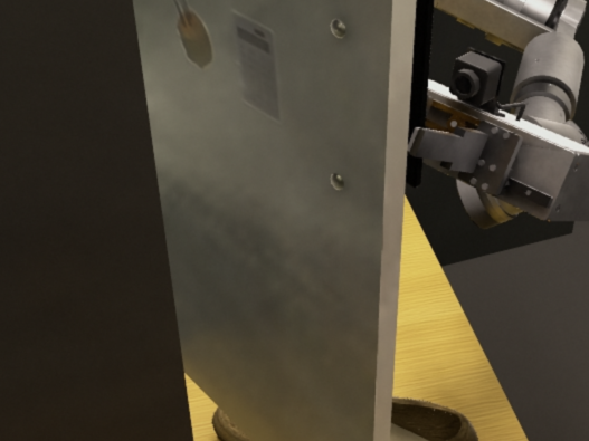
Input: please estimate depth for the surface at 123,131
Output: 17.2 inches.
Input: Which one is more distant from the lens: the surface at 197,223 or the surface at 418,161?
Output: The surface at 197,223.
Input: The surface at 145,131 — depth?
Output: 17.3 inches.
Input: The surface at 228,299 — depth?
Output: 30.8 inches.
